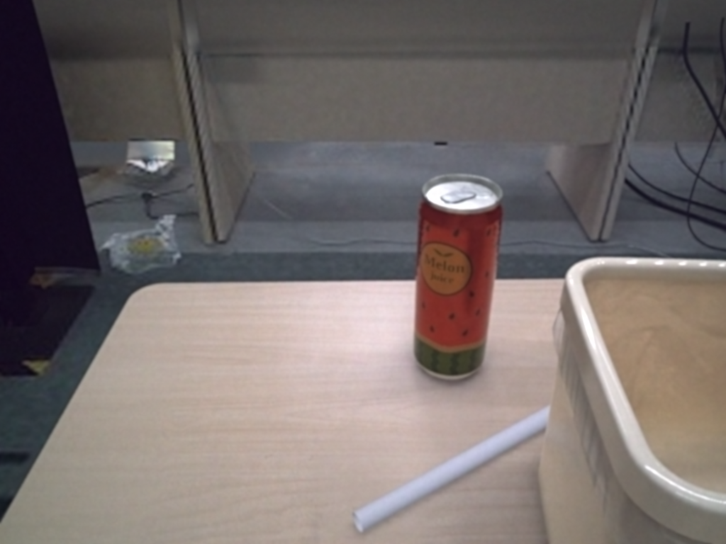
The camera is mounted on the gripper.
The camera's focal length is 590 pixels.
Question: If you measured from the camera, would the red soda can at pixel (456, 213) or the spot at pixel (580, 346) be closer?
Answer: the spot at pixel (580, 346)

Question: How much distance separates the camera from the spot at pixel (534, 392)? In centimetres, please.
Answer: 44 cm

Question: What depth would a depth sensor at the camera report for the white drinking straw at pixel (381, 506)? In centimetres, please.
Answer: 35 cm

